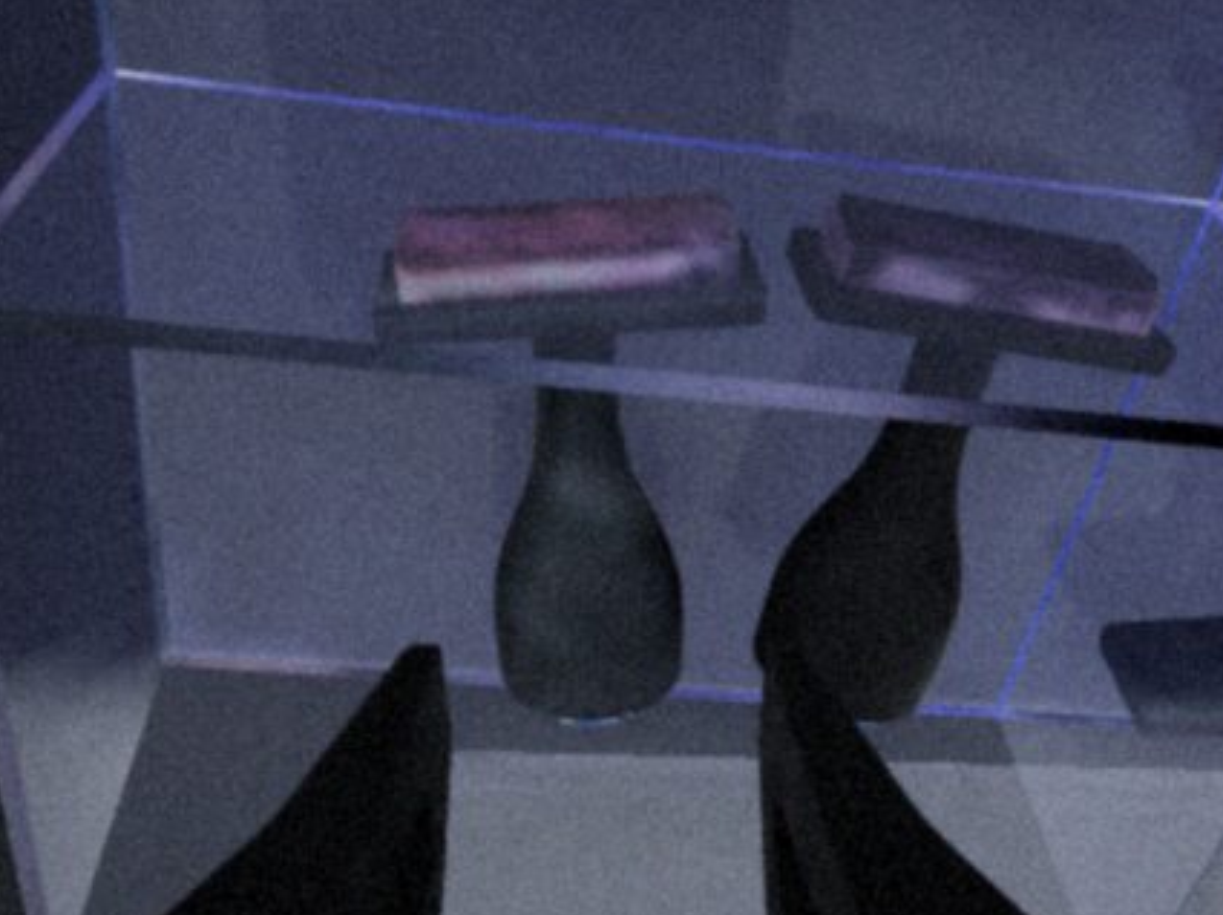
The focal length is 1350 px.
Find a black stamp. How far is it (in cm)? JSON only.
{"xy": [614, 576], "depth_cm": 14.9}
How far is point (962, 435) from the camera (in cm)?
14.7
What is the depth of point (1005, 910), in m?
0.087
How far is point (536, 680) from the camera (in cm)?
15.7
